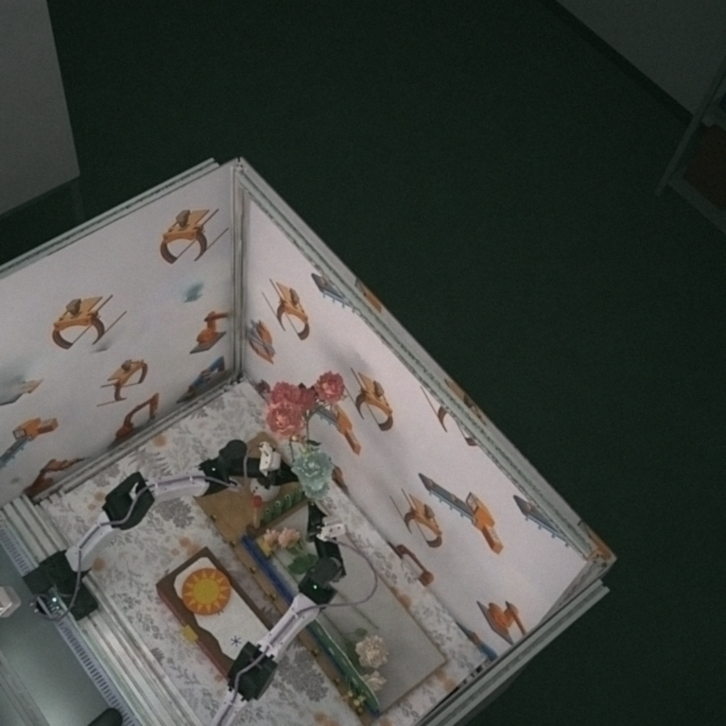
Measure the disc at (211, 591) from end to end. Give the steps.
Real size ≈ 12.9 cm
Edge pixels: (181, 591), (230, 591)
Size in the image = 230 - 181 = 49 px
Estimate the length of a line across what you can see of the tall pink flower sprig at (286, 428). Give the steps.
Real size ≈ 8.2 cm
Edge pixels: (275, 436), (304, 418)
Size in the image = sqrt((304 - 275)^2 + (436 - 418)^2) = 34 px
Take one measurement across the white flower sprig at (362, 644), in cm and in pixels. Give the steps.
Real size ≈ 9.2 cm
Edge pixels: (347, 654), (377, 636)
Size in the image = sqrt((377 - 347)^2 + (654 - 636)^2) = 35 px
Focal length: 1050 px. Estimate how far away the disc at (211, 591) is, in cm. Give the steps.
Depth = focal length * real size / size in the image = 1050 * 12.9 / 49 = 276.4 cm
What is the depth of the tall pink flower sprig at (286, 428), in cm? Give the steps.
Depth = focal length * real size / size in the image = 1050 * 8.2 / 34 = 253.2 cm
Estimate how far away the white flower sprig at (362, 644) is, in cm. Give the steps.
Depth = focal length * real size / size in the image = 1050 * 9.2 / 35 = 276.0 cm
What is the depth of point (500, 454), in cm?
216.6
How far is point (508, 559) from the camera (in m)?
2.469
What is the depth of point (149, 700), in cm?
273.3
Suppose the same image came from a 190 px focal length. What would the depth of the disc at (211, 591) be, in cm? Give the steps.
Depth = focal length * real size / size in the image = 190 * 12.9 / 49 = 50.0 cm
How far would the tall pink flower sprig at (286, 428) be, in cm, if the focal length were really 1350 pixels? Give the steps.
Depth = focal length * real size / size in the image = 1350 * 8.2 / 34 = 325.6 cm
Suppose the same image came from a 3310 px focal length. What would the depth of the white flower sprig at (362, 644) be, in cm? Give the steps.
Depth = focal length * real size / size in the image = 3310 * 9.2 / 35 = 870.1 cm
